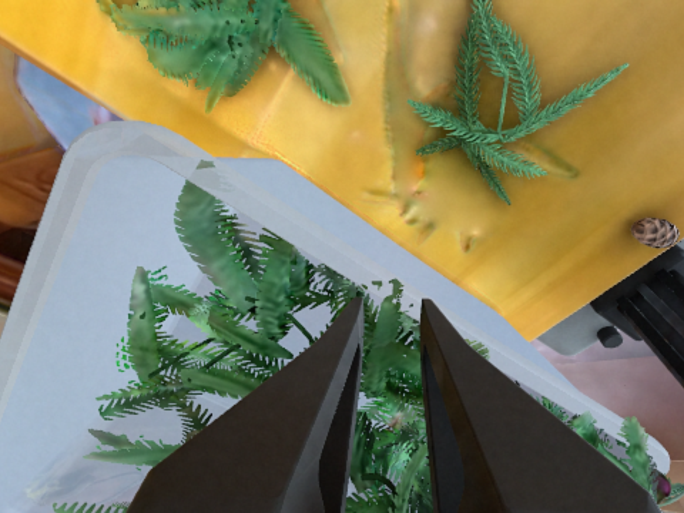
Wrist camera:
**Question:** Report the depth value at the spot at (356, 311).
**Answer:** 0.099 m

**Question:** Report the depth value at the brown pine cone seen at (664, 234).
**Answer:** 0.215 m

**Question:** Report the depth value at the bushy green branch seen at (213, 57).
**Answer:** 0.192 m

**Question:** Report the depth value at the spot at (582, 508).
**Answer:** 0.036 m

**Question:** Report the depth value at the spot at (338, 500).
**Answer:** 0.084 m

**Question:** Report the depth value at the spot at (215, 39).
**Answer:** 0.186 m

